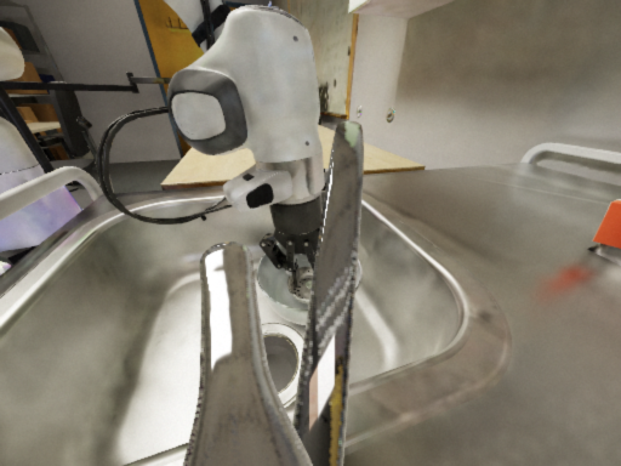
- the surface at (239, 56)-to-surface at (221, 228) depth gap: 22.6 cm
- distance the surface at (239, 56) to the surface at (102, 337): 36.0 cm
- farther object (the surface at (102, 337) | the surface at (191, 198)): the surface at (191, 198)
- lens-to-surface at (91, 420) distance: 22.7 cm
